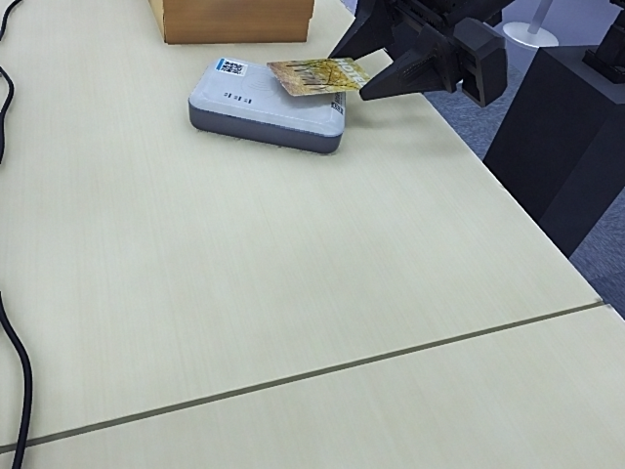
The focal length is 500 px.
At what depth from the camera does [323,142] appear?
0.407 metres

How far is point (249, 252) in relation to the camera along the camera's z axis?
32.9 cm

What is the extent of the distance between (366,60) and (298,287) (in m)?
0.335

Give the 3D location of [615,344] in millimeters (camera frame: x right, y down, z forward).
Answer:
(195, 71, 324)

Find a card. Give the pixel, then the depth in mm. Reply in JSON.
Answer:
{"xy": [314, 72], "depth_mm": 430}

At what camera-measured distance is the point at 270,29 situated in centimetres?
53.4

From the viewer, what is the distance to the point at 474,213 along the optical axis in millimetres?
395

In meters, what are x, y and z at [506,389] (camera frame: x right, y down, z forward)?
(0.111, 0.089, 0.288)

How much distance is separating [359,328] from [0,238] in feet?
0.735

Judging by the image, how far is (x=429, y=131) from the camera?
470 mm

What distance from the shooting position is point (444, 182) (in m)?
0.418

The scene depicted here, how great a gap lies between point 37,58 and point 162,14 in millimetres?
121

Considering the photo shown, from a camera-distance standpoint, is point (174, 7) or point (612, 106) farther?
point (612, 106)

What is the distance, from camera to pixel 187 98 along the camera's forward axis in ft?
1.458

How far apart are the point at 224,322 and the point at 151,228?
0.088 metres

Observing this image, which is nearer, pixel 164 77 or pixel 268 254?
pixel 268 254

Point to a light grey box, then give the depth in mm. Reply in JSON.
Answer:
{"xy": [239, 96], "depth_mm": 410}

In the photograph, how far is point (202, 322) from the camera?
0.287 metres

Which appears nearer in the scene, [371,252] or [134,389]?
[134,389]
